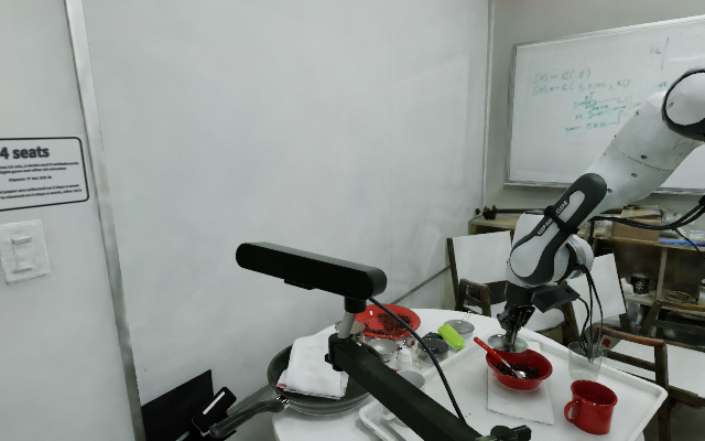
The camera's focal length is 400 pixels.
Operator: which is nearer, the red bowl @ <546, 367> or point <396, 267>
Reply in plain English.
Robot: The red bowl @ <546, 367>, I think.
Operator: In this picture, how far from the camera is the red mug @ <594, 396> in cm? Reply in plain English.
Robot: Approximately 92.6 cm.
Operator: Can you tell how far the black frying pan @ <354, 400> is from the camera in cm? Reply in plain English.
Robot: Somewhere near 93.4 cm.
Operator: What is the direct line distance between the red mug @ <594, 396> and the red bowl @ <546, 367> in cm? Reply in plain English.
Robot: They're about 12.5 cm apart.
